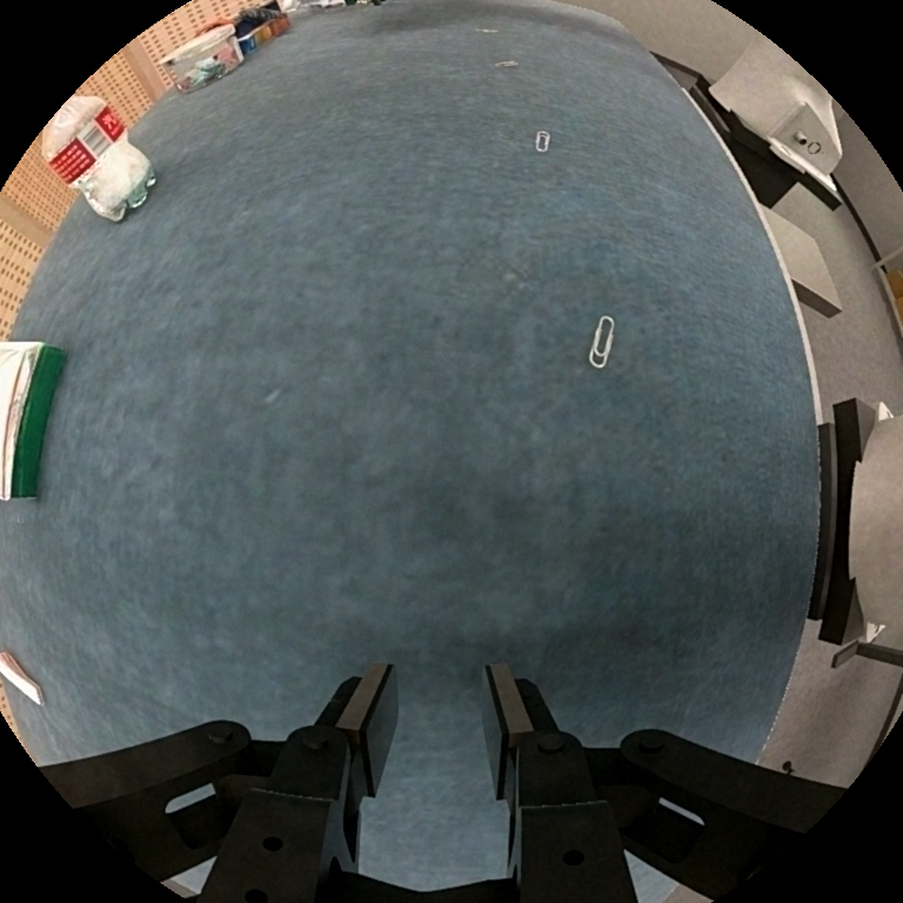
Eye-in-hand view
Say how the jaws should travel, in their own frame, to arrive at the spot at (854,456). I need it in millimetres.
=> 279mm to the right / 73mm up / 40mm forward.
Where is the spot at (48,400) left-right relative to the gripper fingers, and how far in millimetres?
=> 282mm to the left.
Is it an upward or downward move in the gripper's image to point at the cola bottle near (139,194)?
=> Up.
Given the gripper's current pointing direction, how far ahead of the fingertips is the spot at (48,400) in millimetres?
=> 38mm.
